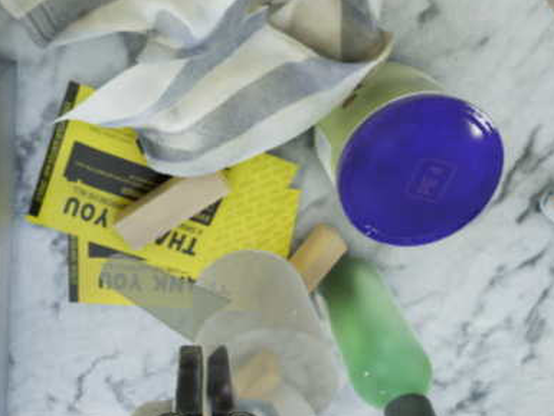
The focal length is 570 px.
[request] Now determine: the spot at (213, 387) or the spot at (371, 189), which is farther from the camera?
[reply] spot at (371, 189)
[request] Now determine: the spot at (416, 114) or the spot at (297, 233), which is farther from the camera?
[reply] spot at (297, 233)
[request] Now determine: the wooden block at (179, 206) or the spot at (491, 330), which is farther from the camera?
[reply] spot at (491, 330)
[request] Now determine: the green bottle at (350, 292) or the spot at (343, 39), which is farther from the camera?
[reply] green bottle at (350, 292)
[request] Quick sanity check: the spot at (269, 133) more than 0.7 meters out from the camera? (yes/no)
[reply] No.
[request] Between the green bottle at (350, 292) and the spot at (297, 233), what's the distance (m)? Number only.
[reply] 0.05
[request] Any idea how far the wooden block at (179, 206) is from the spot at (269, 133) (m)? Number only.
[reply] 0.08
